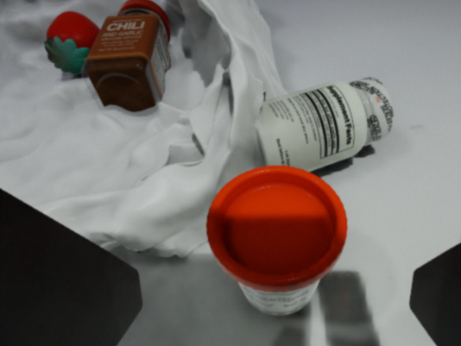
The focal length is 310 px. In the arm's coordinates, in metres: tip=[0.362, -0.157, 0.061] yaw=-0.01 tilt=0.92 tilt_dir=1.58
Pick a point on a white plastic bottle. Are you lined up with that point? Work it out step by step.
White plastic bottle: at (331, 115)
Spot straight below the gripper: (278, 343)
Gap right in the image ≈ 0.030 m
Gap up in the image ≈ 0.104 m
Image right, in the arm's axes = (cos(yaw), sin(yaw)) = (cos(-0.01), sin(-0.01)) = (1.000, -0.010)
Image up, in the arm's axes = (-sin(yaw), cos(yaw)) = (0.010, 1.000)
Move = gap right · image right + gap up · image up = 0.030 · (1.000, -0.010) + 0.104 · (0.010, 1.000) = (0.031, 0.104) m
New position = tip + move = (0.362, -0.157) + (0.031, 0.104) = (0.393, -0.053) m
Length of the move = √(0.031² + 0.104²) = 0.109 m
Lined up (within 0.02 m)? 0.109 ≥ 0.02, so no
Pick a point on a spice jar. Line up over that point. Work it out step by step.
Spice jar: at (116, 55)
Spot straight below the gripper: (278, 343)
Gap right in the image ≈ -0.104 m
Gap up in the image ≈ 0.169 m
Image right, in the arm's axes = (cos(yaw), sin(yaw)) = (cos(-0.01), sin(-0.01)) = (1.000, -0.010)
Image up, in the arm's axes = (-sin(yaw), cos(yaw)) = (0.010, 1.000)
Move = gap right · image right + gap up · image up = -0.104 · (1.000, -0.010) + 0.169 · (0.010, 1.000) = (-0.102, 0.170) m
New position = tip + move = (0.362, -0.157) + (-0.102, 0.170) = (0.260, 0.013) m
Length of the move = √((-0.102)² + 0.170²) = 0.198 m
Lined up before moving (within 0.02 m)? 0.198 ≥ 0.02, so no
